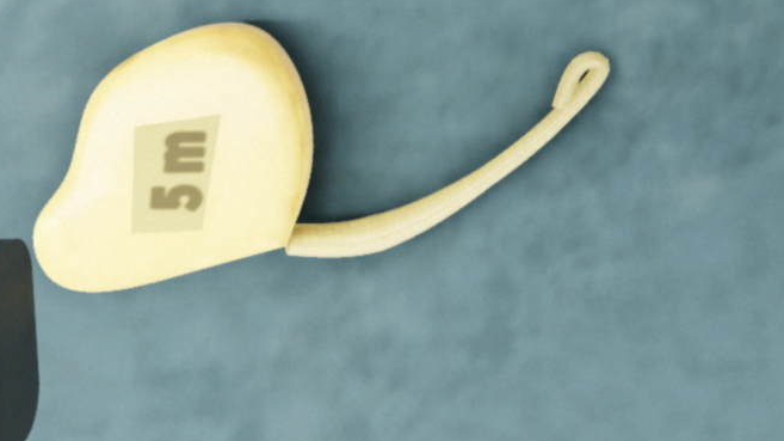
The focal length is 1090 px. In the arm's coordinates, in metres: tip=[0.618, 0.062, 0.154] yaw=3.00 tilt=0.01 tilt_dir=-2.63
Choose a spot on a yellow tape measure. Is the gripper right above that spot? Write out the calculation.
Yellow tape measure: at (150, 194)
Where the gripper would land: (418, 57)
Error right in the image ≈ -0.080 m
Error up in the image ≈ -0.036 m
Image right, in the arm's axes = (cos(yaw), sin(yaw)) = (cos(3.00), sin(3.00)) = (-0.990, 0.141)
Image up, in the arm's axes = (-sin(yaw), cos(yaw)) = (-0.141, -0.990)
Move = error right × image right + error up × image up = -0.080 × (-0.990, 0.141) + (-0.036) × (-0.141, -0.990) = (0.084, 0.024) m
New position = tip + move = (0.618, 0.062) + (0.084, 0.024) = (0.702, 0.086) m
Distance to move = √(0.084² + 0.024²) = 0.087 m
Lined up (within 0.02 m)? 0.087 ≥ 0.02, so no
